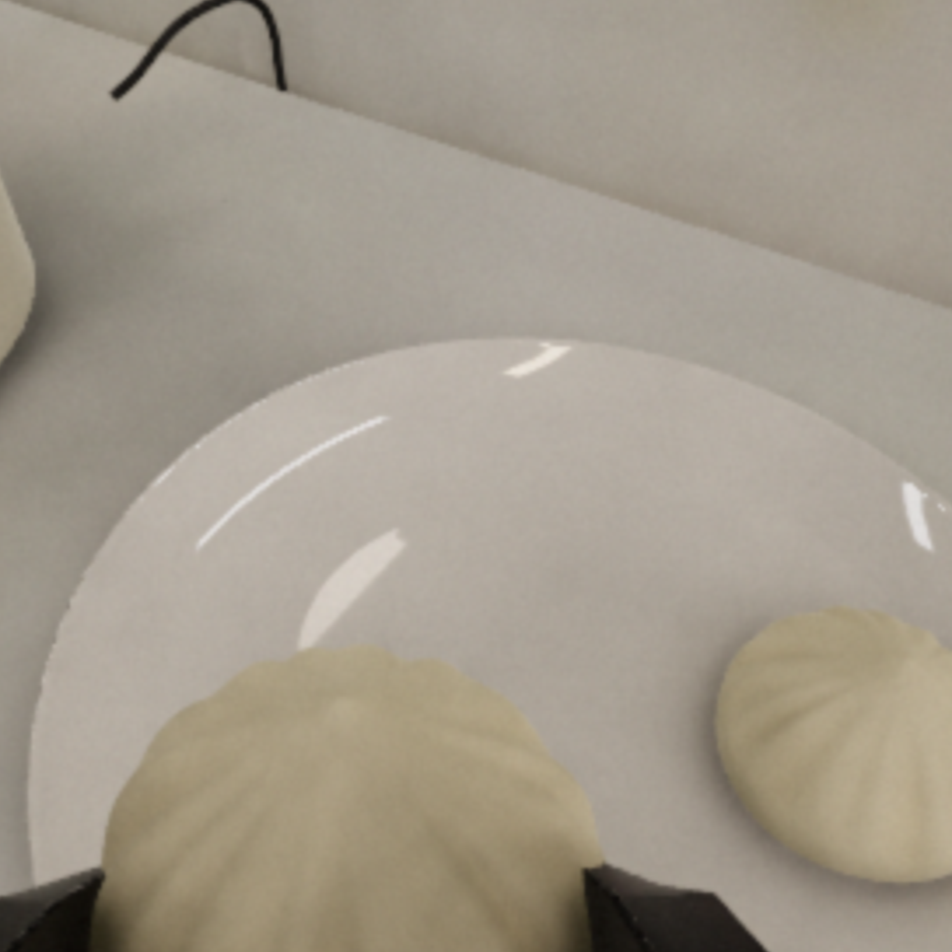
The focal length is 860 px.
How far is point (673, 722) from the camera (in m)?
0.271
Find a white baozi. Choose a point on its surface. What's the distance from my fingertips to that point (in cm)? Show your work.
Where the fingertips would meet: at (351, 870), depth: about 13.9 cm
White baozi: at (873, 799), depth: about 21.9 cm
Ahead = object depth - fingertip depth = 21.9 - 13.9 = 8.0 cm
Right of the fingertips: about 13.0 cm
Down from the fingertips: about 2.0 cm
Total distance = sqrt(ahead^2 + right^2 + down^2) = sqrt(8.0^2 + 13.0^2 + 2.0^2) = 15.4 cm
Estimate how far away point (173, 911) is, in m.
0.106
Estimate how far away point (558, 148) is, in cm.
52.5
